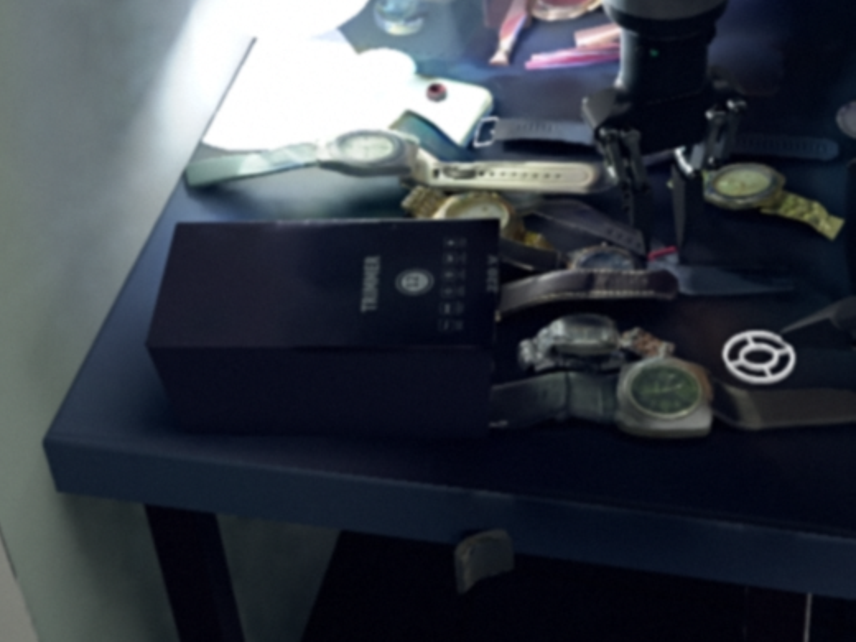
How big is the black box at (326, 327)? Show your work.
Real span ≈ 19.5 cm
Edge pixels: (150, 327), (495, 327)
Span in pixels = 495 - 150 = 345 px
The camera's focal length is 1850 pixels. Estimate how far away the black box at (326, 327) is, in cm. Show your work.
Depth = focal length · real span / span in pixels = 1850 · 19.5 / 345 = 104.6 cm
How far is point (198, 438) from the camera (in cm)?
109.7
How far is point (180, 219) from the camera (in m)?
1.257
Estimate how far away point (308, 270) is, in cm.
107.3
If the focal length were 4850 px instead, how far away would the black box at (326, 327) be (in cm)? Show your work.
Depth = focal length · real span / span in pixels = 4850 · 19.5 / 345 = 274.1 cm
